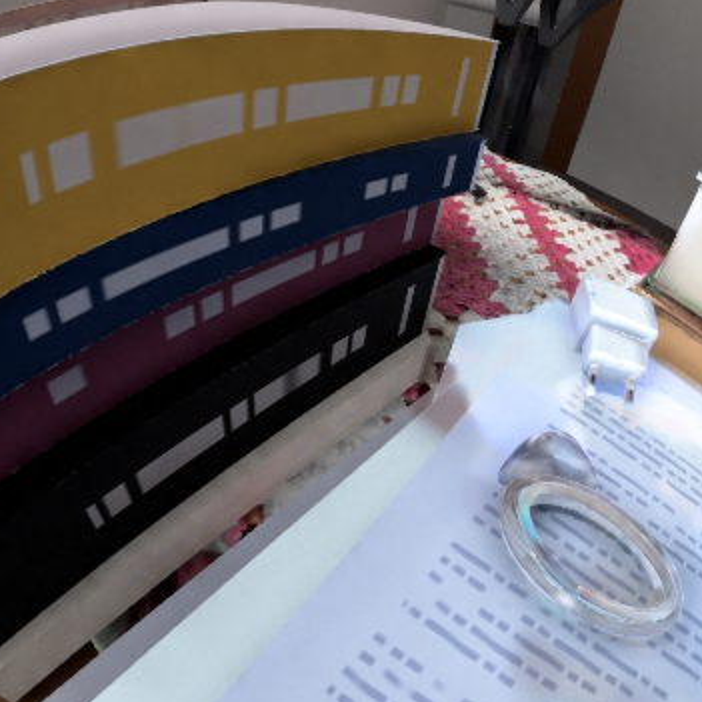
[request] What's the camera's distance to the white phone charger at (603, 339)?
[reply] 19.1 centimeters.
[request] Length of the straight line joining the white phone charger at (603, 339) and the paperback at (63, 501)?
[reply] 19.6 centimeters.
[request] Say whether the paperback at (63, 501) is located less than 20 centimeters from the camera that shot this. (yes/no)
[reply] Yes.
[request] Which has the larger distance to the camera, the spot at (357, 415) or the spot at (433, 633)?
[reply] The spot at (357, 415).
[request] Report the depth value at the spot at (663, 657).
[reply] 11.0 centimeters.
[request] Can you tell me whether the spot at (31, 543) or the spot at (617, 371) is closer to the camera?
[reply] The spot at (31, 543).
[request] Quick one: depth of the spot at (299, 303)?
[reply] 17.8 centimeters.
[request] What's the depth of the spot at (457, 375) in this frame?
[reply] 19.6 centimeters.
